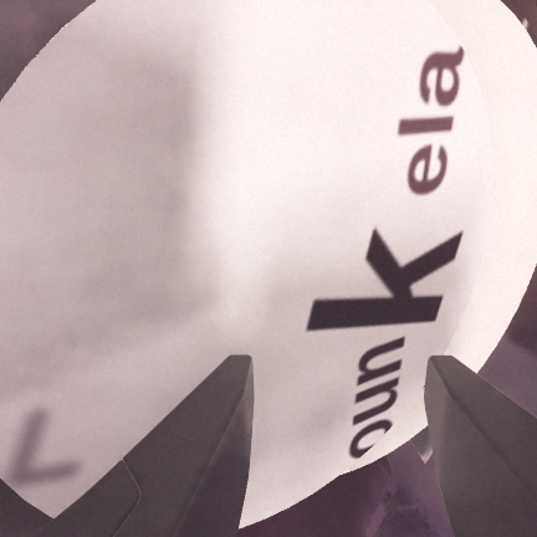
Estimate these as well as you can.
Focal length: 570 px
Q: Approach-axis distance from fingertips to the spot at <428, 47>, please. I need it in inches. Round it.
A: 2 in
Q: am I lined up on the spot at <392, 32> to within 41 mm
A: No
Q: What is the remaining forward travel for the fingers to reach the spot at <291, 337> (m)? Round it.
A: 0.03 m
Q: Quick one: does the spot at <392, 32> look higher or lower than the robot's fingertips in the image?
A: Higher
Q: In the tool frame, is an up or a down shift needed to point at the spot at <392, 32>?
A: Up
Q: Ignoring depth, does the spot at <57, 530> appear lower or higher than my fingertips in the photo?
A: Lower
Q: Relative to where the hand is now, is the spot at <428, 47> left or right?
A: Right
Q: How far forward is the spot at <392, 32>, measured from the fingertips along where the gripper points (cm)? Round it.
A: 4 cm
